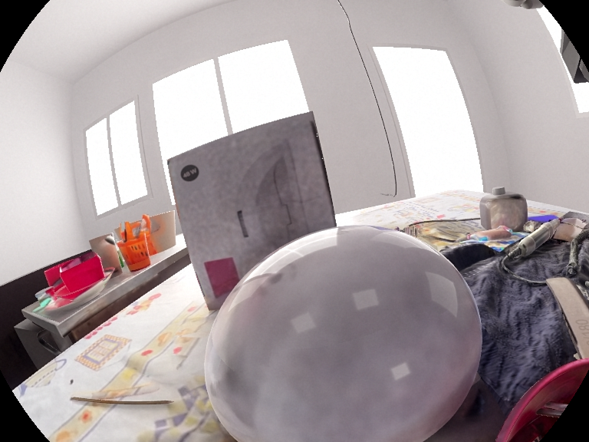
Q1. As seen in the photo, which lies farther from the camera: the translucent rounded dome at pixel (360, 361) or the multicoloured packet at pixel (491, 240)?
A1. the multicoloured packet

Q2. What's nearer the camera in this picture, the wooden stick at pixel (141, 403) or point (506, 247)?
A2. the wooden stick at pixel (141, 403)

Q3. how far away is the silver nail drill handpiece at pixel (527, 243) from the camera in this shot
A3. 166 millimetres

Q4. Give me the direct distance from the translucent rounded dome at pixel (360, 361) to the multicoloured packet at pixel (491, 240).
A4. 287 millimetres

Q5. Where along the depth axis is point (228, 370), counting from the camera?
A5. 93 millimetres

